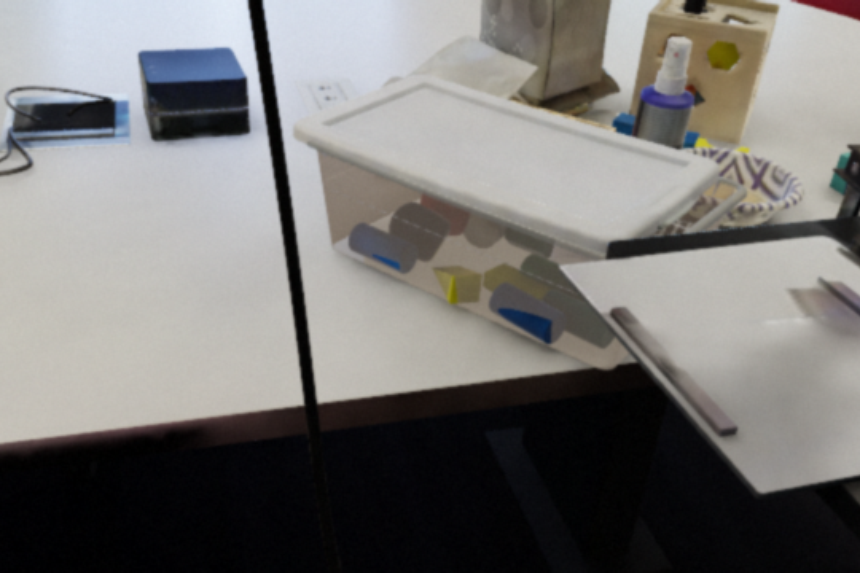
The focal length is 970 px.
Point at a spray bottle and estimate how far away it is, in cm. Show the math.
Position in the image: (656, 99)
Edge pixels: (638, 101), (691, 114)
Size in the image = sqrt((691 - 638)^2 + (114 - 101)^2) = 55 px
Actual size ≈ 5.1 cm
Depth = focal length * actual size / size in the image = 970 * 5.1 / 55 = 89.9 cm
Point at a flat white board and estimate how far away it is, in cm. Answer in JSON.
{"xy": [808, 315], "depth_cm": 58.4}
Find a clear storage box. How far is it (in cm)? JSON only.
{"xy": [441, 233], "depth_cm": 82.0}
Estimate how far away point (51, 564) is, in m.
1.550
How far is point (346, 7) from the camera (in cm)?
164.5
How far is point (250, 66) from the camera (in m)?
1.372
